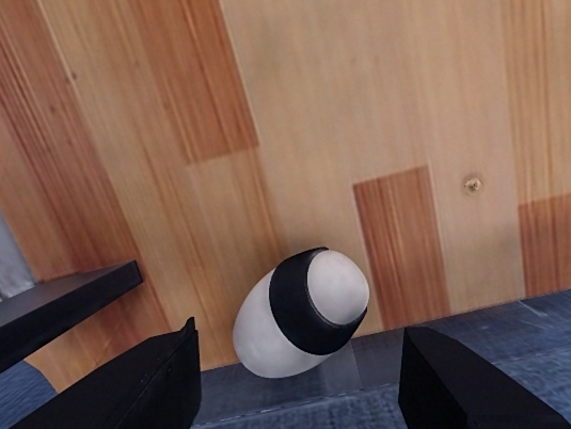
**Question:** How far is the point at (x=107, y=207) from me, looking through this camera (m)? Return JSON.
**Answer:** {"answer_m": 0.113}

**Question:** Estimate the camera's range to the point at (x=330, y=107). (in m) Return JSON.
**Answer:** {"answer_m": 0.099}

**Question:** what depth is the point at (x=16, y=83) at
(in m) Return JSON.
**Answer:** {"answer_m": 0.107}

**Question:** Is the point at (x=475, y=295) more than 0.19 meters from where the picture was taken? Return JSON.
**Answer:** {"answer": false}

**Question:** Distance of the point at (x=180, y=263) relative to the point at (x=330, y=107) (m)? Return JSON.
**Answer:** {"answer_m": 0.087}

